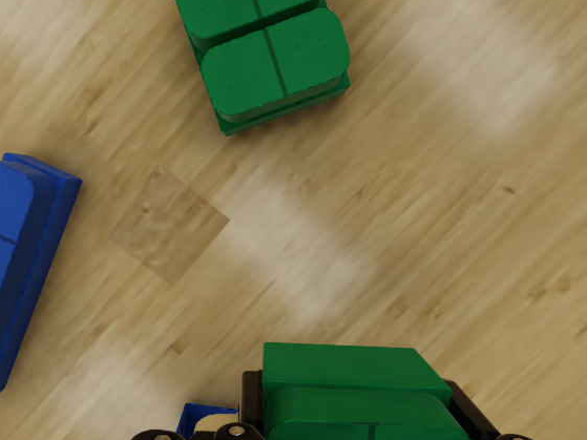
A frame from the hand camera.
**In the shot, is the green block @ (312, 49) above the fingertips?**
yes

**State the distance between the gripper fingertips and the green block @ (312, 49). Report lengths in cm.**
about 13.7 cm

